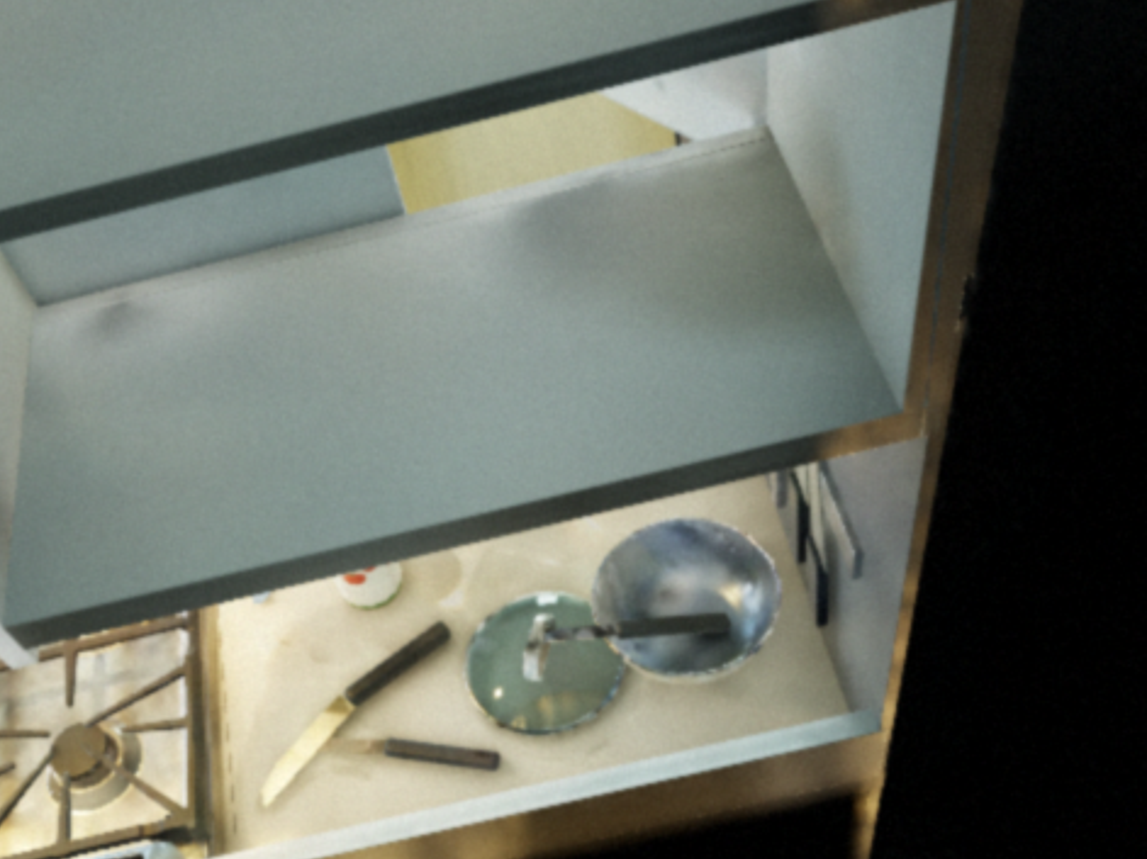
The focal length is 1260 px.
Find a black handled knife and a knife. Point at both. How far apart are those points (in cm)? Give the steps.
Black handled knife: pixel (412, 748), depth ≈ 132.1 cm
Knife: pixel (276, 779), depth ≈ 134.0 cm
Difference in the image plane ≈ 15.1 cm
Depth difference = 134.0 − 132.1 = 1.9 cm
Straight-line distance = √(difference in the image plane² + depth difference²) = √(15.1² + 1.9²) = 15.2 cm
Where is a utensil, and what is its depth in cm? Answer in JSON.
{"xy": [661, 629], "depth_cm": 130.5}
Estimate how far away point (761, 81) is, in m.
0.931
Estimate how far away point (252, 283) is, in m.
0.958
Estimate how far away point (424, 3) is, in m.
0.594
